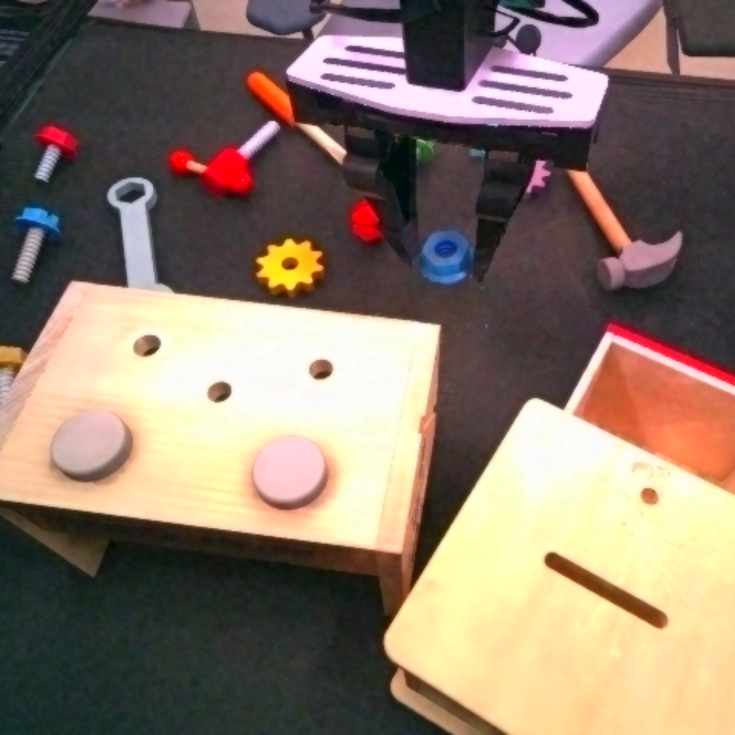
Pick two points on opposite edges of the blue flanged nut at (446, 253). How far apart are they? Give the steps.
Real size ≈ 3.3 cm
Opposite edges: (443, 284), (449, 231)
Size in pixels = √((449 − 443)² + (284 − 231)²) = 53 px
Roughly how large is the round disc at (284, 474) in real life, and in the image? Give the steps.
Real size ≈ 3.3 cm
Opposite edges: (256, 489), (324, 455)
Size in pixels = √((324 − 256)² + (489 − 455)²) = 76 px
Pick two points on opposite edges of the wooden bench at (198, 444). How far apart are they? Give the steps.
Real size ≈ 13.2 cm
Opposite edges: (185, 549), (218, 298)
Size in pixels = √((218 − 185)² + (549 − 298)²) = 253 px
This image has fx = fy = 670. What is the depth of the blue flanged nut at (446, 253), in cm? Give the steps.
Distance from the camera = focal length × real size / size in pixels = 670 × 3.3 / 53 = 41.7 cm
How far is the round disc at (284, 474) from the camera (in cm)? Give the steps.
Distance from the camera = focal length × real size / size in pixels = 670 × 3.3 / 76 = 29.1 cm
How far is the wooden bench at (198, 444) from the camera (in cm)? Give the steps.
Distance from the camera = focal length × real size / size in pixels = 670 × 13.2 / 253 = 35.0 cm
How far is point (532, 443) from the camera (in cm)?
34.5
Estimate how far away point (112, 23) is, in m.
0.733
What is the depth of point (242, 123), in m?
0.646
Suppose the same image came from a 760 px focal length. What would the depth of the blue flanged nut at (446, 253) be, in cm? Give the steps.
Distance from the camera = focal length × real size / size in pixels = 760 × 3.3 / 53 = 47.3 cm
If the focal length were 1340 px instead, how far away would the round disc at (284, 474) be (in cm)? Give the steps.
Distance from the camera = focal length × real size / size in pixels = 1340 × 3.3 / 76 = 58.2 cm
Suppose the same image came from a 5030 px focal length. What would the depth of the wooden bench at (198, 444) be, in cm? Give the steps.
Distance from the camera = focal length × real size / size in pixels = 5030 × 13.2 / 253 = 262.4 cm
